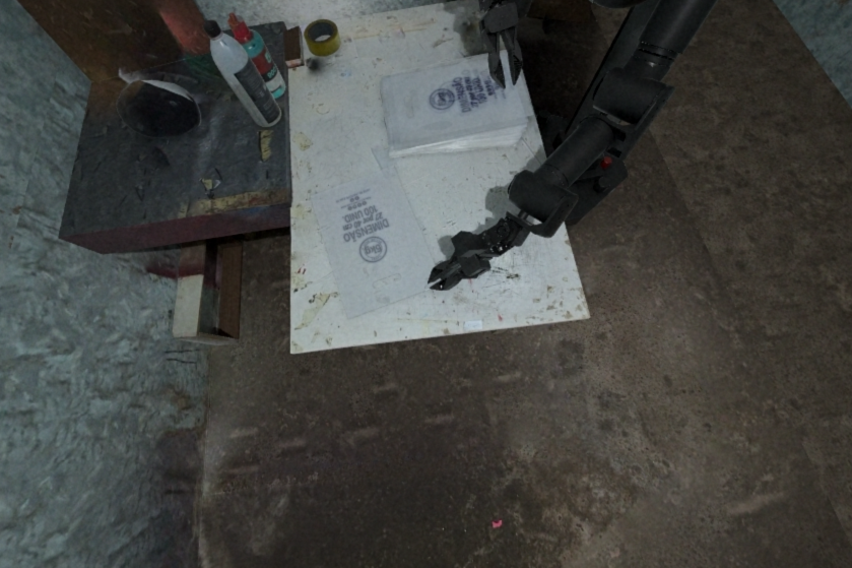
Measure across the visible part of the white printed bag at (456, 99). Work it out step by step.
True size ≈ 40.7 cm
Edges: (389, 113), (517, 88)
Apparent size = √((517 − 389)² + (113 − 88)²) = 130 px
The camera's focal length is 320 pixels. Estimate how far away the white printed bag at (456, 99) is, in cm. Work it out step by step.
Distance from the camera = focal length × true size ÷ apparent size = 320 × 40.7 ÷ 130 = 100.2 cm
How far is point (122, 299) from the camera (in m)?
1.181
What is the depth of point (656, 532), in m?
1.296
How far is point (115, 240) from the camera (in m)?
1.015
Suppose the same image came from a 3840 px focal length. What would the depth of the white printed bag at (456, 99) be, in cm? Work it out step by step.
Distance from the camera = focal length × true size ÷ apparent size = 3840 × 40.7 ÷ 130 = 1202.2 cm
